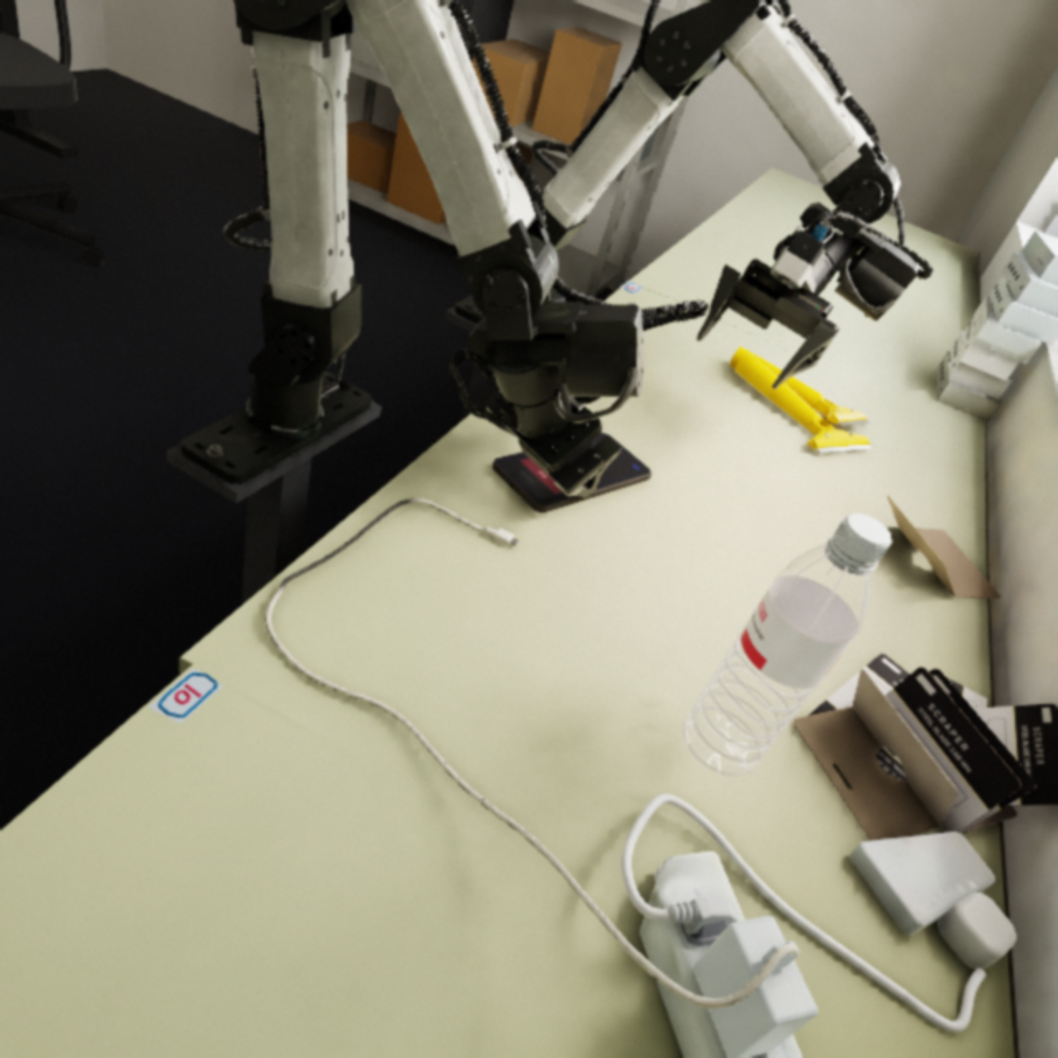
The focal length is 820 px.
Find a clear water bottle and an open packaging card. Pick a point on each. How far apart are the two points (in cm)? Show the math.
Clear water bottle: at (757, 708), depth ≈ 57.2 cm
Open packaging card: at (921, 805), depth ≈ 64.5 cm
Offset across the image ≈ 17.6 cm
Depth offset = 64.5 − 57.2 = 7.3 cm
Total distance = √(offset across the image² + depth offset²) = √(17.6² + 7.3²) = 19.1 cm
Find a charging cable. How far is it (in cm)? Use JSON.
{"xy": [784, 949], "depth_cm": 39.5}
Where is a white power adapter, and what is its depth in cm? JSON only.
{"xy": [906, 875], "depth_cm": 57.6}
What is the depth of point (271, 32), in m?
0.56
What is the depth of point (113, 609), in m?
1.50
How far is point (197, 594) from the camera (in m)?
1.57
